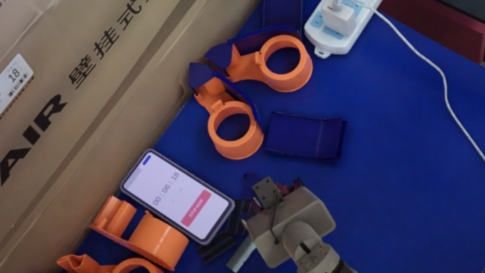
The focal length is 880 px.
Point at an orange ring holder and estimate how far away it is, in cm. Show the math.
Pixel: (149, 232)
Opposite edges: (130, 249), (149, 212)
Span in pixels = sqrt((149 - 130)**2 + (249 - 212)**2) = 42 px
Physical span ~ 6.2 cm
Distance from the camera = focal length * physical span / span in pixels = 880 * 6.2 / 42 = 129.9 cm
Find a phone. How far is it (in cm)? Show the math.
Pixel: (203, 212)
Opposite edges: (162, 218), (192, 173)
Span in pixels = sqrt((192 - 162)**2 + (218 - 173)**2) = 54 px
Physical span ~ 8.1 cm
Distance from the camera = focal length * physical span / span in pixels = 880 * 8.1 / 54 = 132.0 cm
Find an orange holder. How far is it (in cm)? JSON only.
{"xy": [246, 48], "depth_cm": 140.4}
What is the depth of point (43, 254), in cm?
126.1
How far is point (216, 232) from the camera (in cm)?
129.8
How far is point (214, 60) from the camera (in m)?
1.36
